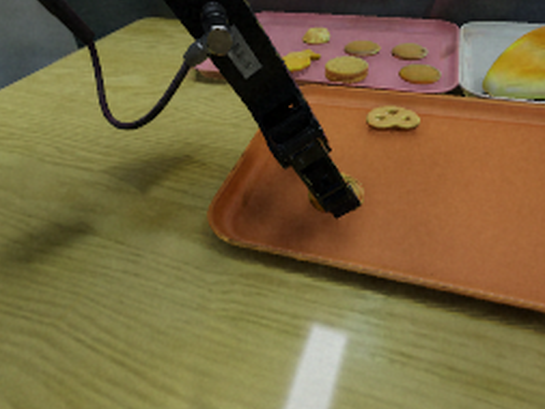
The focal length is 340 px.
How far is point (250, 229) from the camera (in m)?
0.228
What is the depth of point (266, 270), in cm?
20.8
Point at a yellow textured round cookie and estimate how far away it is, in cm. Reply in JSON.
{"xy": [334, 69], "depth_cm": 36.6}
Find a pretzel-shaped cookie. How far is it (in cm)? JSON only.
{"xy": [406, 117], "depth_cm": 30.1}
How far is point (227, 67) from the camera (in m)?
0.145
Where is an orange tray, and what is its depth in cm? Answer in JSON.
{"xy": [474, 224], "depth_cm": 22.0}
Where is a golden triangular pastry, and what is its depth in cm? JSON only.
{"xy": [539, 61], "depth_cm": 31.2}
